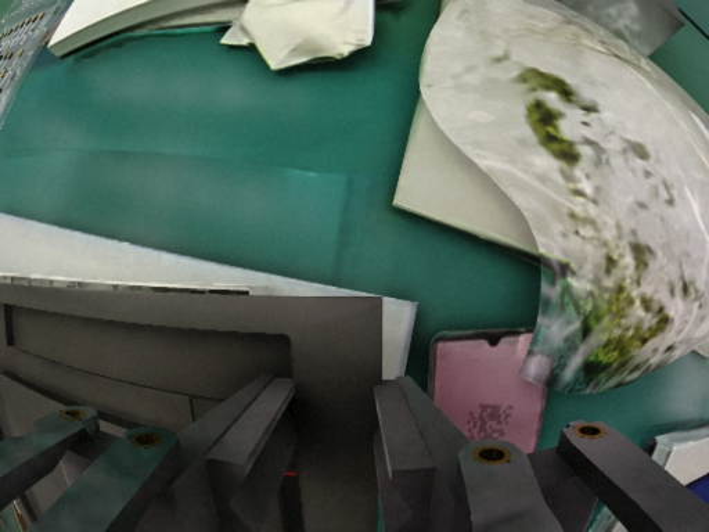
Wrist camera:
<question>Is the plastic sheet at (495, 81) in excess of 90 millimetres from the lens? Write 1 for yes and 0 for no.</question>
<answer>1</answer>
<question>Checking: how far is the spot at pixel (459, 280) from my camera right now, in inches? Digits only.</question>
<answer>6.1</answer>
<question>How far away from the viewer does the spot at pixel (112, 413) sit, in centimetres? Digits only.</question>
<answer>10.3</answer>
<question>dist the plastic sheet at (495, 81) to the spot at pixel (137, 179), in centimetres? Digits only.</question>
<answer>21.6</answer>
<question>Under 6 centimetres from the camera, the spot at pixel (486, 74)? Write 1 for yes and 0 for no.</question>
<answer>0</answer>
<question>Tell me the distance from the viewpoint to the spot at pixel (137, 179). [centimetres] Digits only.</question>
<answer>16.1</answer>
